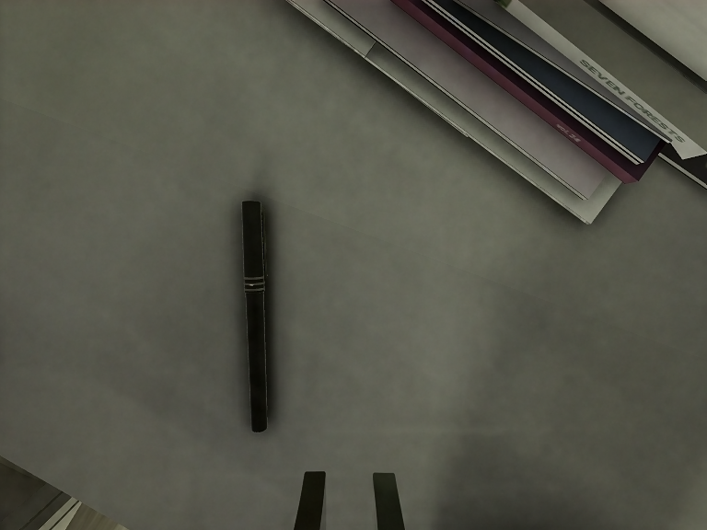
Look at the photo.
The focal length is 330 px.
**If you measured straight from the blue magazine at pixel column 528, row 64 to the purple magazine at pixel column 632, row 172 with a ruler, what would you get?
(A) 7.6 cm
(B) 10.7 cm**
(A)

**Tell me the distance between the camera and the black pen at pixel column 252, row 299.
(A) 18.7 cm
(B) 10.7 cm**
(A)

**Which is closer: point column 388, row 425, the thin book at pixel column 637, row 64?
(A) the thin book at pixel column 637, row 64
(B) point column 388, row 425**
(A)

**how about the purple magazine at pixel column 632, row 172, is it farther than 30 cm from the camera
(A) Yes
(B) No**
(B)

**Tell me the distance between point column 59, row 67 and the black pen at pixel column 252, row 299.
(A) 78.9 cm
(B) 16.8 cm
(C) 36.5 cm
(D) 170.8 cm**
(B)

